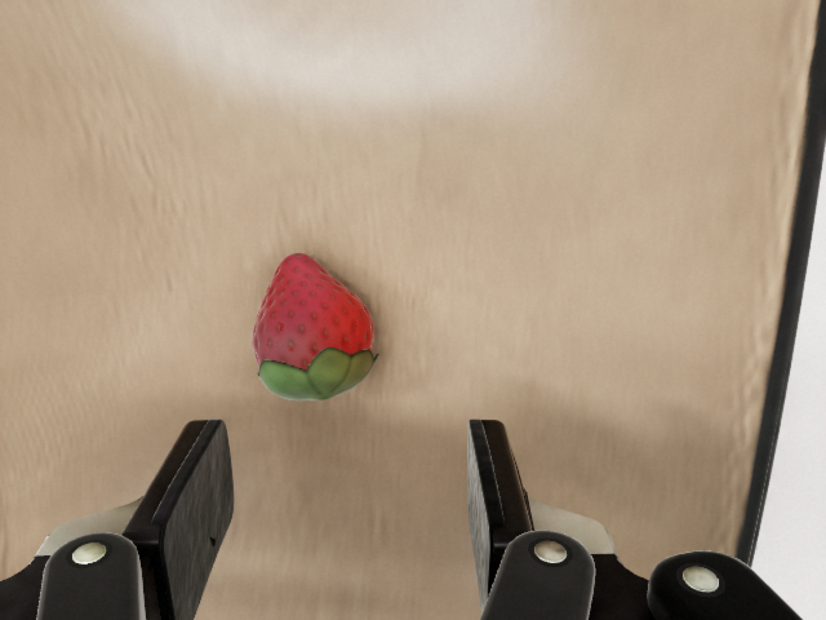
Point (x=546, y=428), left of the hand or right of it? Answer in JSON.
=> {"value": "right"}
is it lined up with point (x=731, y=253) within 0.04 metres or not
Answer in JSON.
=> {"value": false}
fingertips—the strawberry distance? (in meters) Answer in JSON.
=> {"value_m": 0.044}
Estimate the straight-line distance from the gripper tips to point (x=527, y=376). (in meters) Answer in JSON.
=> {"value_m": 0.063}
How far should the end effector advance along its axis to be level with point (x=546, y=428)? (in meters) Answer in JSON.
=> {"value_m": 0.042}
